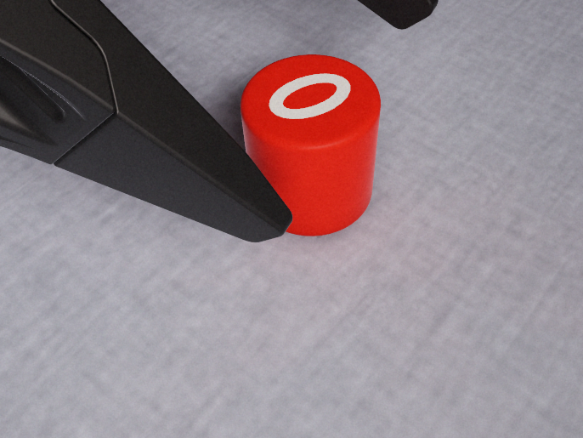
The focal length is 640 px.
Quick one: the spot at 145,67 or the red cylinder located at 321,158, which is farther out from the camera?
That's the red cylinder located at 321,158.

Check whether the distance from the camera to the spot at 192,177 is below 1.8 inches. Write 1 for yes and 0 for no.
0

How much distance lies between the spot at 579,26 and the red cylinder located at 321,158, point to point? A rough figure will do.
Estimated: 4 inches.

What's the distance to the spot at 45,192 from the camera position? A rough figure will do.
I'd estimate 6 inches.

How far away does the spot at 336,352 sit from the point where this was shot? A rough figure will do.
I'd say 5 inches.

What distance is the spot at 7,370 from the camera at? A rough figure will do.
5 inches from the camera.

